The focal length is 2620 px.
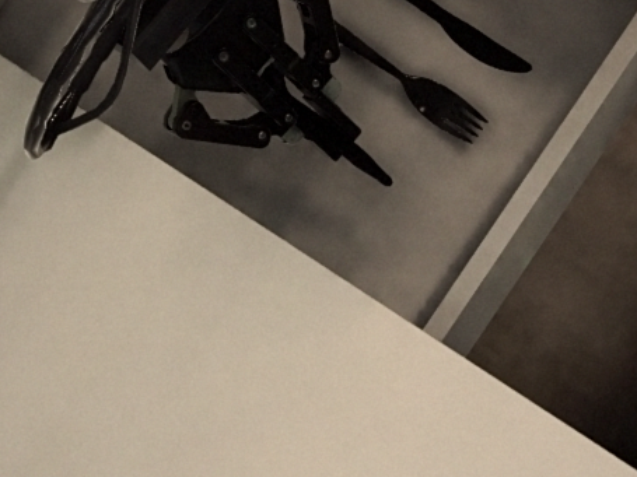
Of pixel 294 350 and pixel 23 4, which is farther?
pixel 23 4

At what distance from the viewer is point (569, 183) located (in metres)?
1.596

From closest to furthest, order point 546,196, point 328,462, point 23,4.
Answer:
1. point 328,462
2. point 546,196
3. point 23,4

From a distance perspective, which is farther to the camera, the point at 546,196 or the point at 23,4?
the point at 23,4

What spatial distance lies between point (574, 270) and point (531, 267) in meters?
0.039

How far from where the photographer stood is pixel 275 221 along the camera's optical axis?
1641 mm

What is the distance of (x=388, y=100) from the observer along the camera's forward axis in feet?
5.401

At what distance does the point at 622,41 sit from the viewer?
1.545 meters

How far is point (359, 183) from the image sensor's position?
64.50 inches

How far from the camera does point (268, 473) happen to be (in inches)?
57.43

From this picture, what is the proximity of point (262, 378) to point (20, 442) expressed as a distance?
0.468 feet

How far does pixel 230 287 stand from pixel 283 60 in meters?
0.153

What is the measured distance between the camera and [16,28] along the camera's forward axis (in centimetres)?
169.3

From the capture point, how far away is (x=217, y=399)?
147.1cm

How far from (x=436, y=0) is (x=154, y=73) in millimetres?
185

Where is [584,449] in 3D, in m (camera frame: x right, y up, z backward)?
(0.146, -0.116, -1.435)

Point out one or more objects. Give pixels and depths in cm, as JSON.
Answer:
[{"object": "black plastic fork", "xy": [422, 98], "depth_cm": 163.8}]

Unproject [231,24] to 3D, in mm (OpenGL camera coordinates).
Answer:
(-51, 126, -1544)
